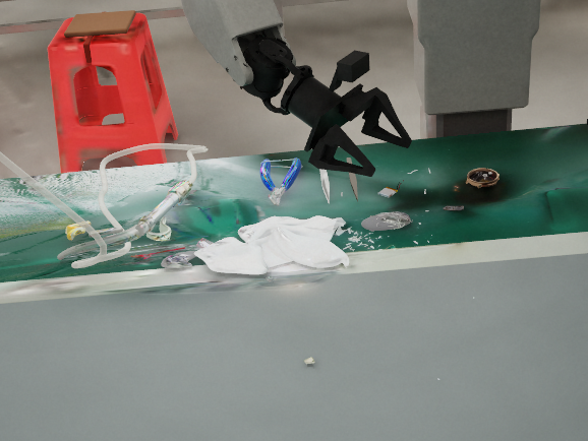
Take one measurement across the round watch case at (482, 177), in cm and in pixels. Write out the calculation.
Physical size ≈ 4.3 cm
Edges: (467, 177), (498, 177)
Apparent size = 498 − 467 = 31 px
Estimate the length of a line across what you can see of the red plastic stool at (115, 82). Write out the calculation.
Physical size ≈ 36.8 cm
Edges: (52, 100), (160, 71)
Apparent size = √((160 − 52)² + (100 − 71)²) = 112 px
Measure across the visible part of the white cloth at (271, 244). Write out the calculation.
Physical size ≈ 18.2 cm
Edges: (194, 252), (330, 239)
Apparent size = √((330 − 194)² + (252 − 239)²) = 137 px
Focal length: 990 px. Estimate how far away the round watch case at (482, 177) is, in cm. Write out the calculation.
Distance from the camera = focal length × physical size / apparent size = 990 × 4.3 / 31 = 137.3 cm
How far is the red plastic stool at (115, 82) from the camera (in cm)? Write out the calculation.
Distance from the camera = focal length × physical size / apparent size = 990 × 36.8 / 112 = 325.3 cm
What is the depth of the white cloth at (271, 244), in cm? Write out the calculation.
Distance from the camera = focal length × physical size / apparent size = 990 × 18.2 / 137 = 131.5 cm
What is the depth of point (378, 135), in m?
1.370
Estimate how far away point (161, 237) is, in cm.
134.7
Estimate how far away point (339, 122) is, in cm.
136.3
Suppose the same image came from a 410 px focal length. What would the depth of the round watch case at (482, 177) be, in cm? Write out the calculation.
Distance from the camera = focal length × physical size / apparent size = 410 × 4.3 / 31 = 56.9 cm
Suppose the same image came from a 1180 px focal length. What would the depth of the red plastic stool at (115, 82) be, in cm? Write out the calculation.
Distance from the camera = focal length × physical size / apparent size = 1180 × 36.8 / 112 = 387.7 cm
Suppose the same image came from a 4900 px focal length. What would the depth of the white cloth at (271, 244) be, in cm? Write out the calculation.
Distance from the camera = focal length × physical size / apparent size = 4900 × 18.2 / 137 = 650.9 cm
